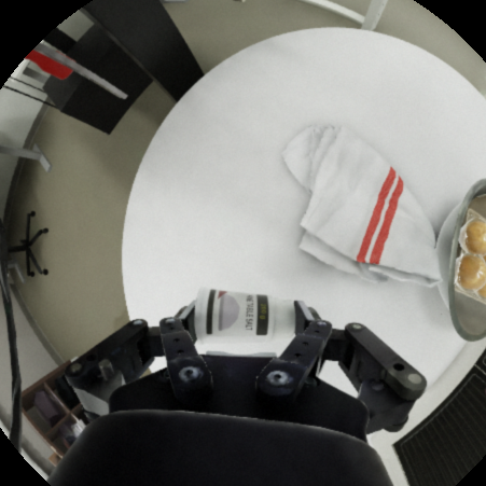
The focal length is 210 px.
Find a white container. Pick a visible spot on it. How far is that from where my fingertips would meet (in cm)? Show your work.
Where the fingertips would meet: pixel (247, 311), depth ≈ 15.7 cm
White container: pixel (234, 324), depth ≈ 13.0 cm
Ahead = object depth − fingertip depth = 13.0 − 15.7 = -2.7 cm
Right of the fingertips ≈ -0.8 cm
Down from the fingertips ≈ 0.2 cm
Total distance = √(ahead² + right² + down²) = √((-2.7)² + (-0.8)² + 0.2²) = 2.8 cm
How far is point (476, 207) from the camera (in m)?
0.158
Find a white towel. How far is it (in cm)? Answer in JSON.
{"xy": [392, 239], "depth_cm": 16.9}
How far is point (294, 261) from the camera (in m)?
0.236
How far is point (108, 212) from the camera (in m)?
1.055
